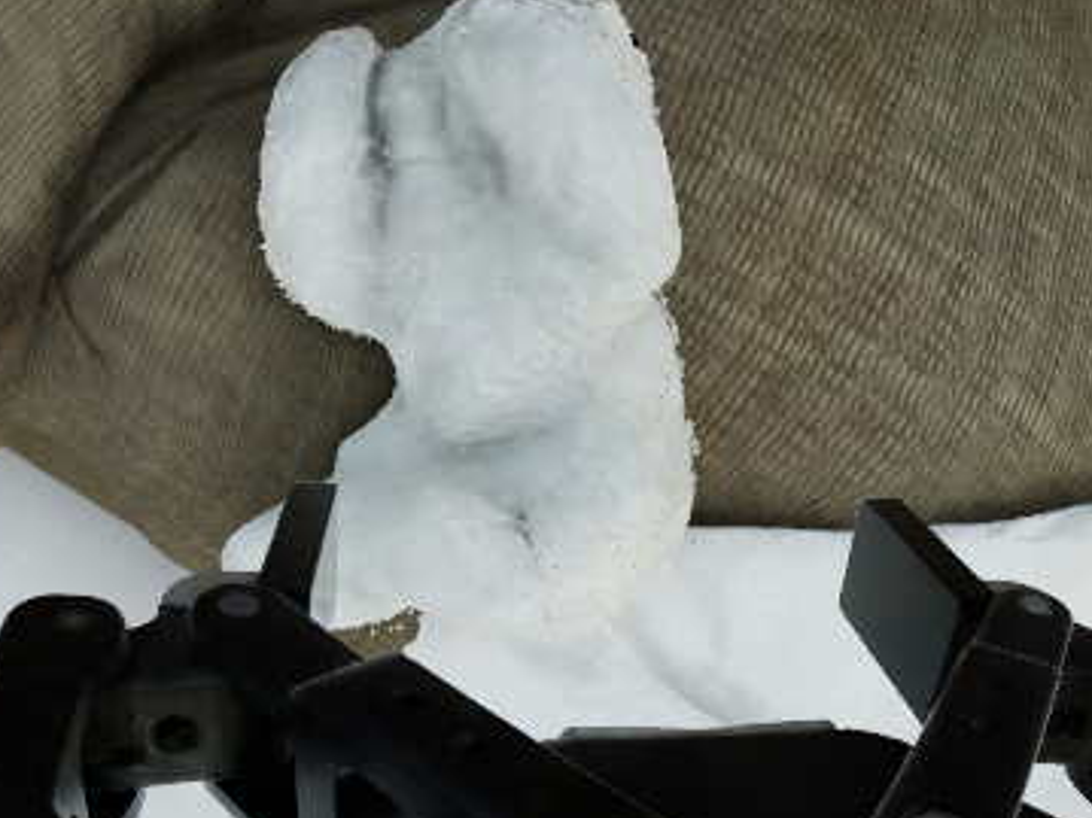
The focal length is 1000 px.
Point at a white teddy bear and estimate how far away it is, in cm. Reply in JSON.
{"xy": [564, 217], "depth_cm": 20.8}
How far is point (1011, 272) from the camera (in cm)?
30.2
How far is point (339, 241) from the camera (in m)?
0.245
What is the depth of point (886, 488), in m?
0.292
